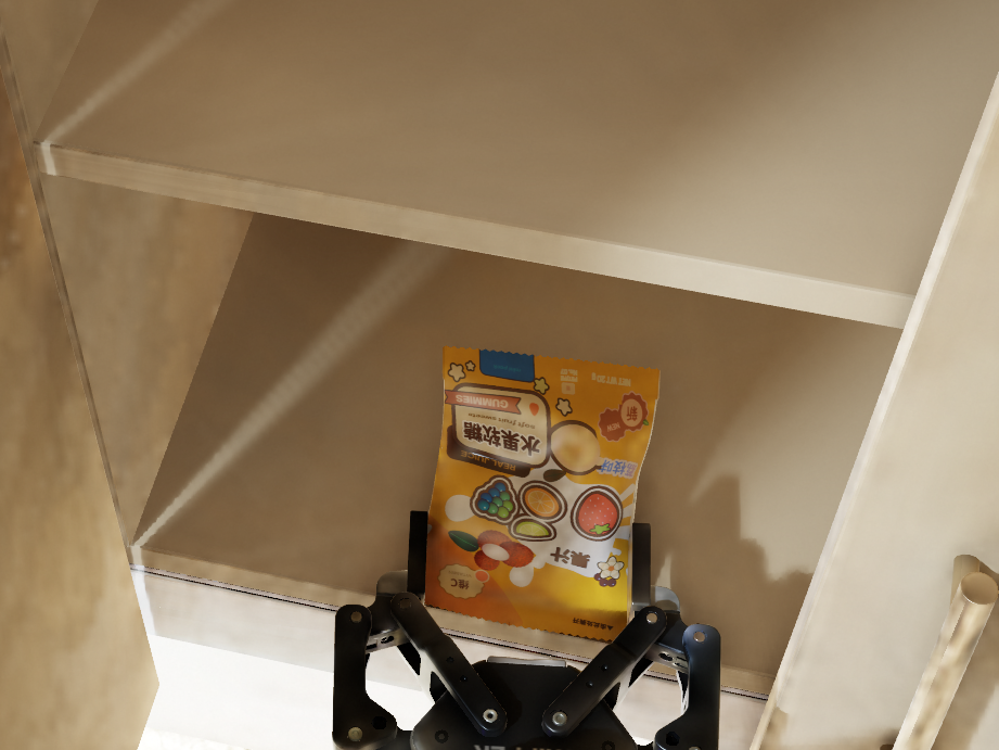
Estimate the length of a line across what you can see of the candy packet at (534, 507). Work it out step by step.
Physical size ≈ 10.7 cm
Opposite edges: (521, 626), (552, 358)
Size in the image = √((552 − 521)² + (626 − 358)²) = 270 px
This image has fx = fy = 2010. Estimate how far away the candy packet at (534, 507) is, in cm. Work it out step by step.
Distance from the camera = focal length × physical size / size in the image = 2010 × 10.7 / 270 = 79.7 cm
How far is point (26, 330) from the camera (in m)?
0.620
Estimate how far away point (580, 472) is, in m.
0.789
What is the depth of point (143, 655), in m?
0.837
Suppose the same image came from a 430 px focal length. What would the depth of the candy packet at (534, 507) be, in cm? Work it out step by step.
Distance from the camera = focal length × physical size / size in the image = 430 × 10.7 / 270 = 17.0 cm
